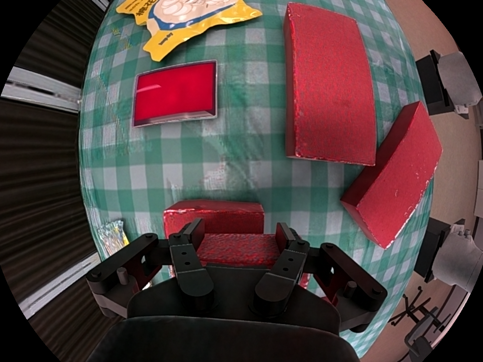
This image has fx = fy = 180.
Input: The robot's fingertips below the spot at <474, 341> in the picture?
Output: No.
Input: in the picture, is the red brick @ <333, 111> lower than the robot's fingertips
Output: No.
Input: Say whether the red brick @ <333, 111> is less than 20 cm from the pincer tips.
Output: Yes.
